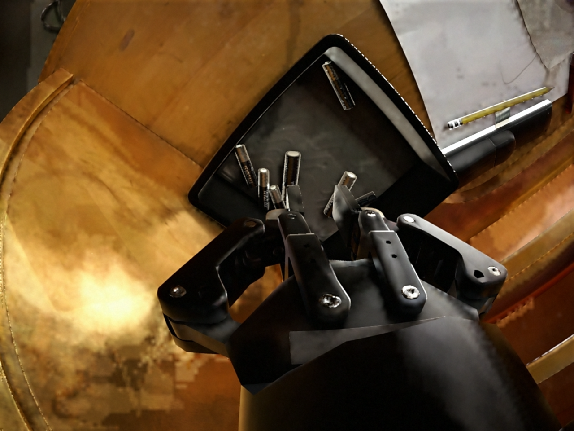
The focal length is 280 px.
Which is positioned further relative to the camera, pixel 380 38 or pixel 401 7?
pixel 380 38

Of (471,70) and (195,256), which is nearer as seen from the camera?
(195,256)

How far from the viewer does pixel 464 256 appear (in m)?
0.099

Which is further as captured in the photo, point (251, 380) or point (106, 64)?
point (106, 64)

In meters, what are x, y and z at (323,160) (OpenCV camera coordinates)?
(0.033, -0.050, 0.253)

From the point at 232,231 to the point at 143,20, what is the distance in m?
0.188

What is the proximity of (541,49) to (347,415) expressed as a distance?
374mm

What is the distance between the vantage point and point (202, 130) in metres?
0.243

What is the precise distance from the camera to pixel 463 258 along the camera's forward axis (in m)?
0.098

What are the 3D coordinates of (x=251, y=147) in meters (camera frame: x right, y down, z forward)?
(-0.031, -0.061, 0.246)

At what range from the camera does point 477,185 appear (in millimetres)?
325

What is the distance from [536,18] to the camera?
6.12 inches

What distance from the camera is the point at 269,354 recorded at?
66 millimetres

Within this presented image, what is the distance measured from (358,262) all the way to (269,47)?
7.16 inches

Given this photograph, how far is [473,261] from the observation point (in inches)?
3.76

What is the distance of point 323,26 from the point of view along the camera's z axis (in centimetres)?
18.6

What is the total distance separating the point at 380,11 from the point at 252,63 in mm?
114
